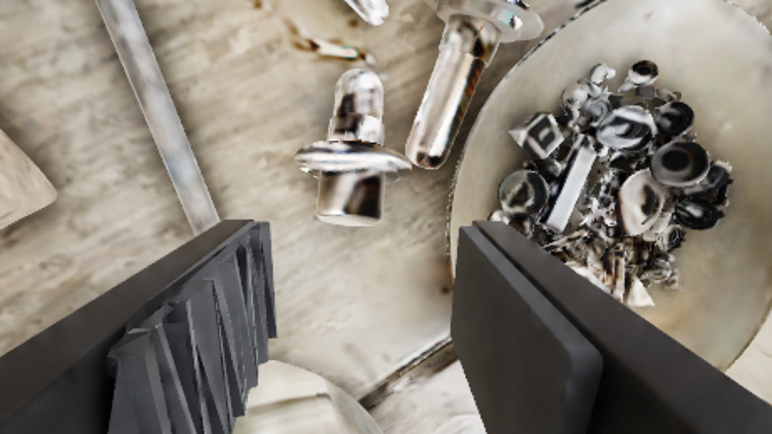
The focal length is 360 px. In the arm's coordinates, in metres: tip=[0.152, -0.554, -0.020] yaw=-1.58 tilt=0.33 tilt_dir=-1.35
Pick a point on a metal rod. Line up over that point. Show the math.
Metal rod: at (200, 217)
Going straight down, the gripper lands at: (314, 226)
Error right in the picture ≈ -0.039 m
Error up in the picture ≈ 0.008 m
Picture right, in the arm's axes = (cos(yaw), sin(yaw)) = (cos(-1.58), sin(-1.58)) = (-0.009, -1.000)
Picture up, in the arm's axes = (-sin(yaw), cos(yaw)) = (1.000, -0.009)
Move = error right × picture right + error up × picture up = -0.039 × (-0.009, -1.000) + 0.008 × (1.000, -0.009) = (0.008, 0.039) m
Goal = tip + move = (0.152, -0.554) + (0.008, 0.039) = (0.160, -0.515) m
Length of the move = √(0.008² + 0.039²) = 0.040 m
Lined up before the move (within 0.02 m)? 0.040 ≥ 0.02, so no
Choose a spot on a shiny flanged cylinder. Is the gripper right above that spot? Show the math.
Shiny flanged cylinder: at (335, 160)
Going straight down, the gripper lands at: (314, 226)
Error right in the picture ≈ 0.003 m
Error up in the picture ≈ 0.026 m
Picture right, in the arm's axes = (cos(yaw), sin(yaw)) = (cos(-1.58), sin(-1.58)) = (-0.009, -1.000)
Picture up, in the arm's axes = (-sin(yaw), cos(yaw)) = (1.000, -0.009)
Move = error right × picture right + error up × picture up = 0.003 × (-0.009, -1.000) + 0.026 × (1.000, -0.009) = (0.026, -0.003) m
Goal = tip + move = (0.152, -0.554) + (0.026, -0.003) = (0.178, -0.557) m
Length of the move = √(0.026² + (-0.003)²) = 0.026 m
Lined up (within 0.02 m)? 0.026 ≥ 0.02, so no
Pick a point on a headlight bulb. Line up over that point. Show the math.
Headlight bulb: at (473, 32)
Going straight down, the gripper lands at: (314, 226)
Error right in the picture ≈ 0.049 m
Error up in the picture ≈ 0.065 m
Picture right, in the arm's axes = (cos(yaw), sin(yaw)) = (cos(-1.58), sin(-1.58)) = (-0.009, -1.000)
Picture up, in the arm's axes = (-sin(yaw), cos(yaw)) = (1.000, -0.009)
Move = error right × picture right + error up × picture up = 0.049 × (-0.009, -1.000) + 0.065 × (1.000, -0.009) = (0.065, -0.050) m
Goal = tip + move = (0.152, -0.554) + (0.065, -0.050) = (0.217, -0.604) m
Length of the move = √(0.065² + (-0.050)²) = 0.082 m
Lined up before the move (within 0.02 m)? 0.082 ≥ 0.02, so no
